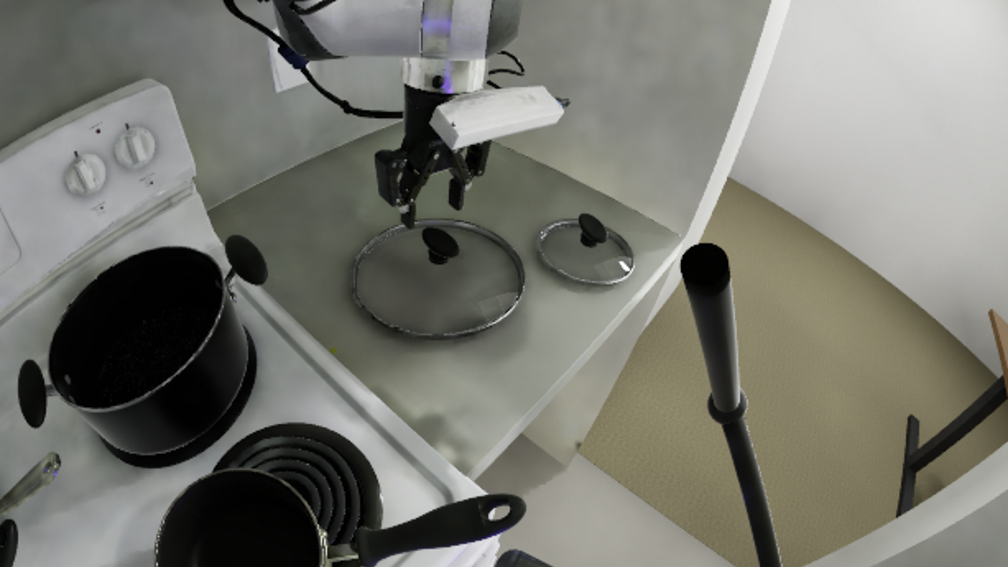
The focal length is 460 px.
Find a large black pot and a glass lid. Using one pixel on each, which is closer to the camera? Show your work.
Large black pot: at (109, 313), depth ≈ 45.5 cm
Glass lid: at (466, 268), depth ≈ 58.1 cm
Comparison: 45.5 < 58.1
Closer to the camera: large black pot
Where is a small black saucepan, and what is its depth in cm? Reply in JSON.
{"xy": [249, 523], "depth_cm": 37.3}
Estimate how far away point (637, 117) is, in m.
0.652
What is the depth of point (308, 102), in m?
0.731
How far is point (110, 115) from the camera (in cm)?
39.8
